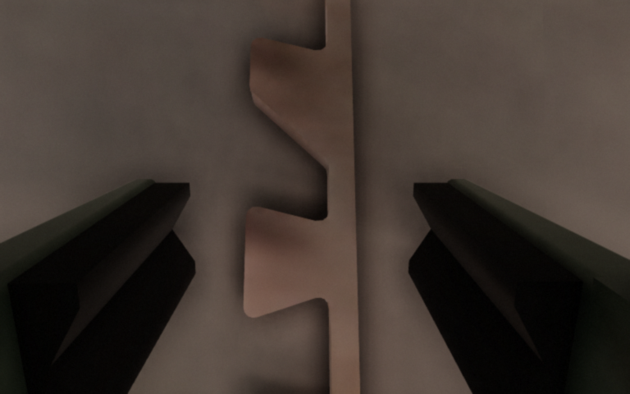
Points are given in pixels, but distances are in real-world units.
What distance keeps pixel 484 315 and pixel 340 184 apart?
0.173ft

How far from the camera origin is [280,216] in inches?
4.31

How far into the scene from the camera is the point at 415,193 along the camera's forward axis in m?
0.096

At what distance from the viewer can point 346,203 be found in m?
0.111

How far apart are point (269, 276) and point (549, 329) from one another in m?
0.067

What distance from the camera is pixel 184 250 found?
99 mm

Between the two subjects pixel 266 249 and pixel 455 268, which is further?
pixel 266 249

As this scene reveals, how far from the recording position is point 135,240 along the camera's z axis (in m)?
0.066

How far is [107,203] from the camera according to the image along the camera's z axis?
77 mm

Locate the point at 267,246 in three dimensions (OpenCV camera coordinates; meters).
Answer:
(-0.011, 0.012, 0.108)

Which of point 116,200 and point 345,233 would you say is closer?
point 116,200

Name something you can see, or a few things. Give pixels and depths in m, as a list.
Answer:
- pink foam edge strip (321, 98): 0.116 m

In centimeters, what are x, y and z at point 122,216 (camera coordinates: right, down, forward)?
(-3.1, 0.3, 7.3)

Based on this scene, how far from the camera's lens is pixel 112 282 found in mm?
62

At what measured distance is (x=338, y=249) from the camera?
108 millimetres

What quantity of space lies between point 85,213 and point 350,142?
0.212 ft

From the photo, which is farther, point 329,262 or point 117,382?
point 329,262

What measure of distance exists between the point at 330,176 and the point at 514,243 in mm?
57
